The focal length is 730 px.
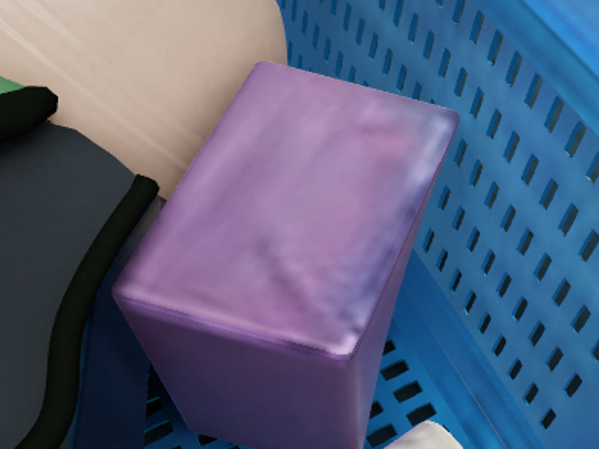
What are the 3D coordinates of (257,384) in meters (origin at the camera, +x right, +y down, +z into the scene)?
(-0.007, 0.032, 0.152)

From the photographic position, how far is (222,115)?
172mm

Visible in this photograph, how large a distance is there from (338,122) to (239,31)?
3.0 cm

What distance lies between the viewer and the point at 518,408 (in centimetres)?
17.9

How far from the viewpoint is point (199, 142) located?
16.9 centimetres

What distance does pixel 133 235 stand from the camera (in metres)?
0.188

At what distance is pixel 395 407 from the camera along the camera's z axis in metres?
0.193

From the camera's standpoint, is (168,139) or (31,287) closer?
(31,287)

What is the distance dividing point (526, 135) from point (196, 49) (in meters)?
0.071

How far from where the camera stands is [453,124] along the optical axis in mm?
161

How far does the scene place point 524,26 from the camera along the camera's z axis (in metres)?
0.144

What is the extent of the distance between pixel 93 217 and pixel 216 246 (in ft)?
0.069

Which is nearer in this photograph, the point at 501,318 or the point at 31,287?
the point at 31,287

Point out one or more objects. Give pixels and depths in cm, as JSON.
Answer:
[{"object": "purple box", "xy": [288, 368], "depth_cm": 14.1}]

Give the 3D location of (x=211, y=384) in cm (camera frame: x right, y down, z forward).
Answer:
(-1.7, 3.3, 16.1)

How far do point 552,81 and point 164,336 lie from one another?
0.294 ft

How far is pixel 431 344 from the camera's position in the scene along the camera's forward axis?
0.660 ft
